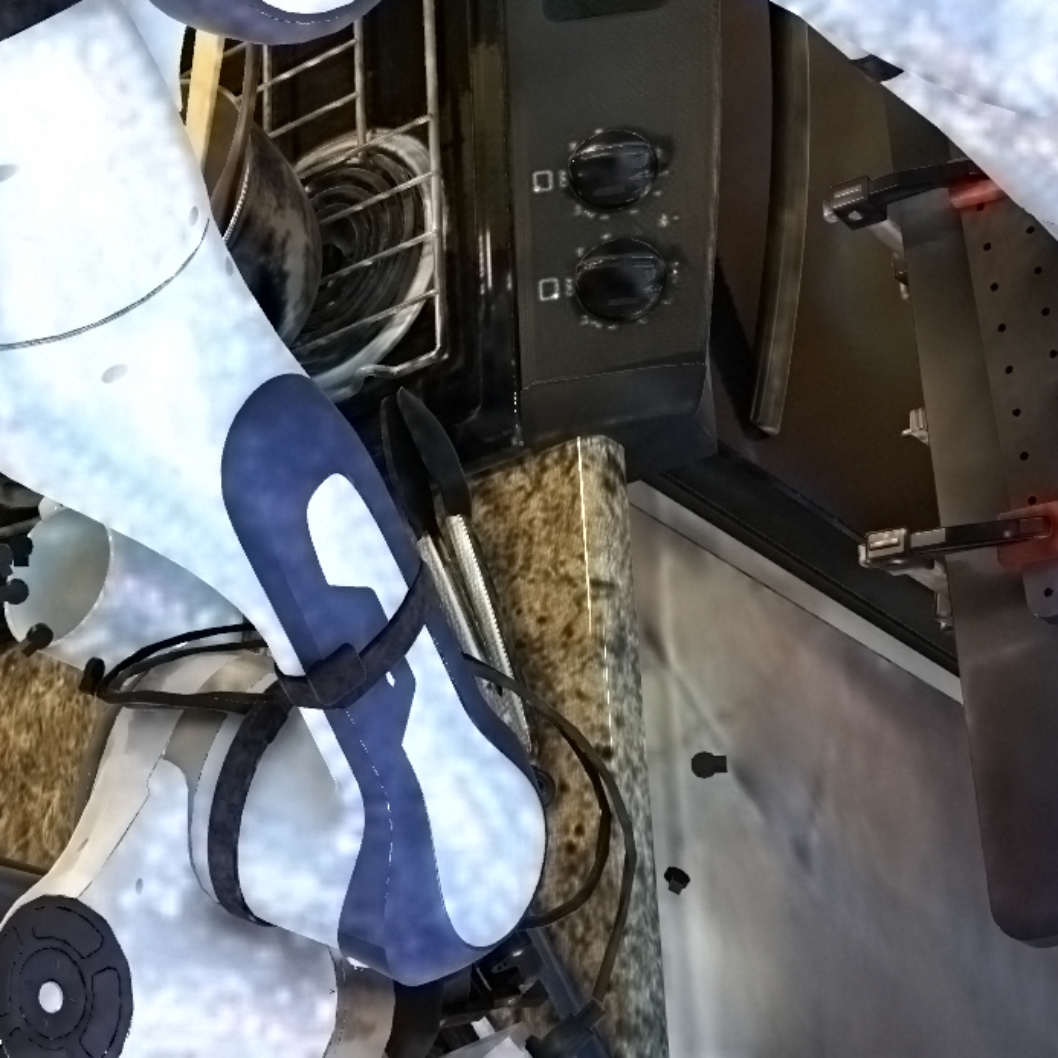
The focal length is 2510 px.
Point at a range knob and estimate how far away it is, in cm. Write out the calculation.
Pixel: (602, 161)
Edge pixels: (581, 201), (644, 138)
Apparent span = √((644 − 581)² + (201 − 138)²) = 89 px
Physical span ≈ 5.5 cm
Depth = focal length × physical span / apparent span = 2510 × 5.5 / 89 = 155.1 cm
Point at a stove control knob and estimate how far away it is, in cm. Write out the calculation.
Pixel: (609, 269)
Edge pixels: (574, 280), (667, 280)
Apparent span = 667 − 574 = 93 px
Physical span ≈ 5.4 cm
Depth = focal length × physical span / apparent span = 2510 × 5.4 / 93 = 145.7 cm
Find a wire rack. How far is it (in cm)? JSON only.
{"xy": [441, 324], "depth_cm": 149.5}
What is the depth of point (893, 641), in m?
1.740
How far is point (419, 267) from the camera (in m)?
1.544
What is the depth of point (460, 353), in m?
1.498
